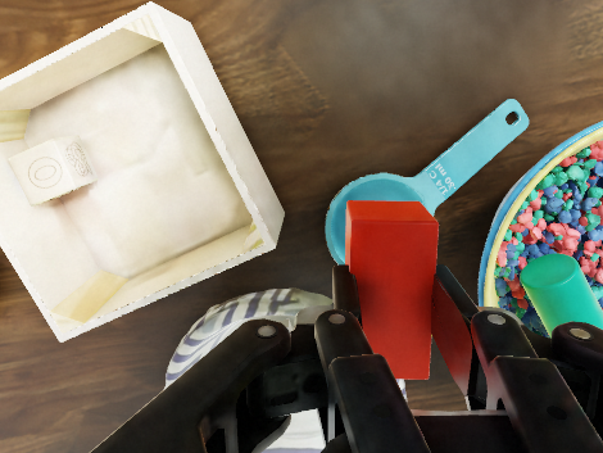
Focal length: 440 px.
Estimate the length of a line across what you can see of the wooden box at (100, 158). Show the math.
Actual span ≈ 13.1 cm
Edges: (47, 55), (171, 293)
Span in pixels = √((171 - 47)² + (293 - 55)²) = 268 px
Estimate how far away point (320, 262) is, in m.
0.29
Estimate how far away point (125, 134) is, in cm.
27.4
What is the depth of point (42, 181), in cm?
25.2
